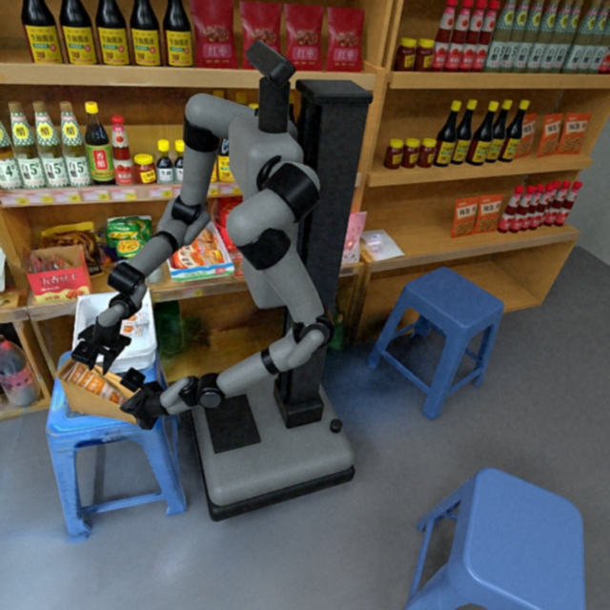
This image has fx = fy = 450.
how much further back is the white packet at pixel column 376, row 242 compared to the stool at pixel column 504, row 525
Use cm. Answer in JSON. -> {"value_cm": 84}
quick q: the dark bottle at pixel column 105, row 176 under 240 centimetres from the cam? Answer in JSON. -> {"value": true}
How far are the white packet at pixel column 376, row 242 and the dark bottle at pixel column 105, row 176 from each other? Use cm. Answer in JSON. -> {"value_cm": 106}
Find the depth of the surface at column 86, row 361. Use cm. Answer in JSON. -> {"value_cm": 95}
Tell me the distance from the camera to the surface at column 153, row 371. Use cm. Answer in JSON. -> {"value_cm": 128}
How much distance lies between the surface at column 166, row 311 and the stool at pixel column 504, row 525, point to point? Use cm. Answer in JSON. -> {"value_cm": 133}
